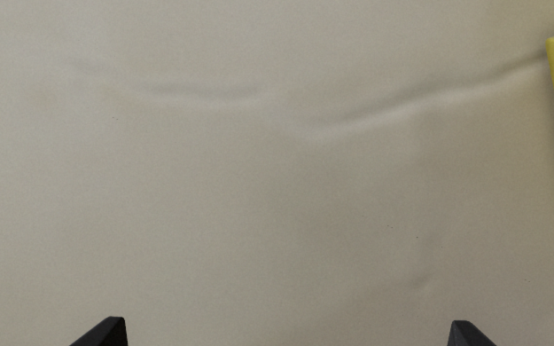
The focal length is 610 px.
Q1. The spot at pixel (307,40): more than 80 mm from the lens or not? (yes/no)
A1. Yes.

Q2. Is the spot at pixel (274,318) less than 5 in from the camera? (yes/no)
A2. No.

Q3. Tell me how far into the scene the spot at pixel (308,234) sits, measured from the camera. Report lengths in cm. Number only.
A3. 17.9

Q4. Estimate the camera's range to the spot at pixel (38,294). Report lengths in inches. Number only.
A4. 7.3

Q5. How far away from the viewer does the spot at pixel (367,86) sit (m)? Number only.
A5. 0.170

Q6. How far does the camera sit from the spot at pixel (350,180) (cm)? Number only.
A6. 17.5

